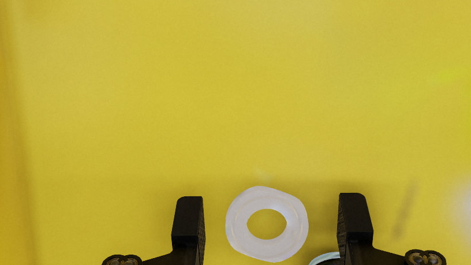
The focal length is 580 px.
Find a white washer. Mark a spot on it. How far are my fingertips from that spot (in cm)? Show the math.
Where the fingertips would meet: pixel (271, 224), depth ~ 18.4 cm
White washer: pixel (233, 226), depth ~ 19.3 cm
Forward = object depth - fingertip depth = 19.3 - 18.4 = 0.9 cm
Right of the fingertips ~ -1.2 cm
Down from the fingertips ~ 0.3 cm
Distance = sqrt(forward**2 + right**2 + down**2) = sqrt(0.9**2 + (-1.2)**2 + 0.3**2) = 1.5 cm
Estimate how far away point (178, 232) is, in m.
0.169
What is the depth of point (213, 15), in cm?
17.5
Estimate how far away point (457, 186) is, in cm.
19.1
